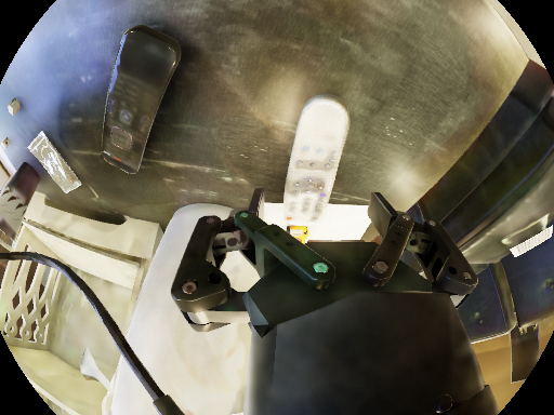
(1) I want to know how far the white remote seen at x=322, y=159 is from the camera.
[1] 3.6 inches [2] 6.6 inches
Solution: 2
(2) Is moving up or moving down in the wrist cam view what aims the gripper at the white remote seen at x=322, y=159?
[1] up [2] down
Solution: 1
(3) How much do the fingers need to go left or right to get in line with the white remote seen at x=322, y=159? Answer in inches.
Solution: Right by 0.2 inches
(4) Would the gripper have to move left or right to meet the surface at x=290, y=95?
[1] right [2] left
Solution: 2
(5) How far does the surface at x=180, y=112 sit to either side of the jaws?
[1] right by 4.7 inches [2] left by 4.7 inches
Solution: 2
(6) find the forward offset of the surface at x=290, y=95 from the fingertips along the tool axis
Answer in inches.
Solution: 0.7 inches
